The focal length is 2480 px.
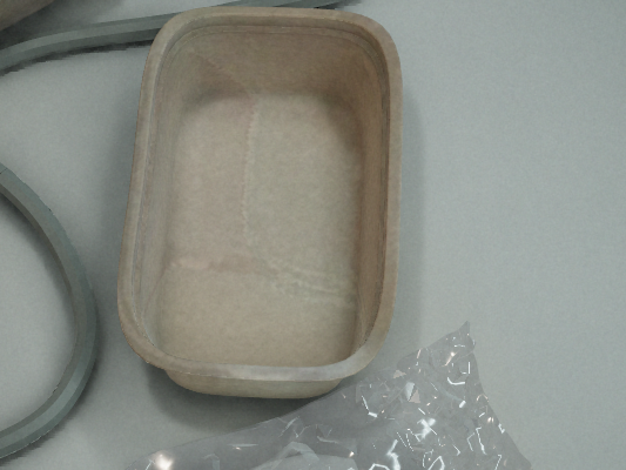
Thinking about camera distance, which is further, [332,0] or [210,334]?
[332,0]

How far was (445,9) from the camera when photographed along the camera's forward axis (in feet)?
3.68

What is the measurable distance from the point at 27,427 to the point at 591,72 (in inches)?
11.97

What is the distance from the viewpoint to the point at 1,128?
108.0 cm

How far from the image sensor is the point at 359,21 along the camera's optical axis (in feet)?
3.46

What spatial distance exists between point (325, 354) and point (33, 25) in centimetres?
21.5

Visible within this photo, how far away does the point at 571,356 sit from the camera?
1.02 m

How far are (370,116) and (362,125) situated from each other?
13mm

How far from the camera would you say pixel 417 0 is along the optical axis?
3.690 ft

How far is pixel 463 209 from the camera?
1062 mm

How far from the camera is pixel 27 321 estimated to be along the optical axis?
1.03m

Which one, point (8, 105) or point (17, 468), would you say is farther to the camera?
point (8, 105)

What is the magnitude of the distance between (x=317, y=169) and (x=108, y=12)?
5.05 inches

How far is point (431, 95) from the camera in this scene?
1095mm

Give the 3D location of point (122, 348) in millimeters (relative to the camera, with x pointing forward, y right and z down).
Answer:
(1020, -78, 47)

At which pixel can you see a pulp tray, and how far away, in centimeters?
[310,257], 104.4 centimeters

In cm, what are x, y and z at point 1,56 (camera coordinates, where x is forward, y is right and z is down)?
(109.0, -13.7, -7.8)
